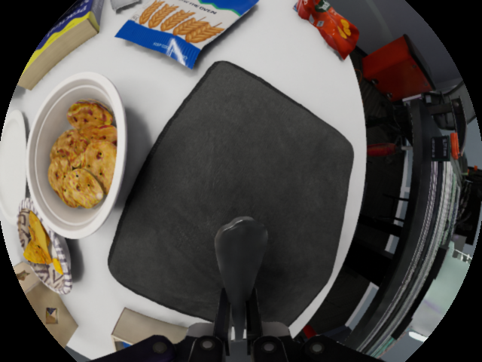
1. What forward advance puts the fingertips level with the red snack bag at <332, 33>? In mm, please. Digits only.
96
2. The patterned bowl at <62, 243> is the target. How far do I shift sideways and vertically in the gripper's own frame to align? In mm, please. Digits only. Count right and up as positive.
[-236, -13]
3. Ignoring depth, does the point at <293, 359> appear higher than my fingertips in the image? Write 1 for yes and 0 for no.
0
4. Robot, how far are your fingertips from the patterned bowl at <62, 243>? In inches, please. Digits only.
9.4
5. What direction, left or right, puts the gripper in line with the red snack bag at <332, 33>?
right
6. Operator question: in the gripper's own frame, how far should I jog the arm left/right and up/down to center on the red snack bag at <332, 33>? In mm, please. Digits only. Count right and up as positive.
[144, 297]
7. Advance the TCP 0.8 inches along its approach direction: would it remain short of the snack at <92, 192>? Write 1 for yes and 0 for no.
1
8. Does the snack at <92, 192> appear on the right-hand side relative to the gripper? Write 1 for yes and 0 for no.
0
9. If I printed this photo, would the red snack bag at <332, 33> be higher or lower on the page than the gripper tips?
higher
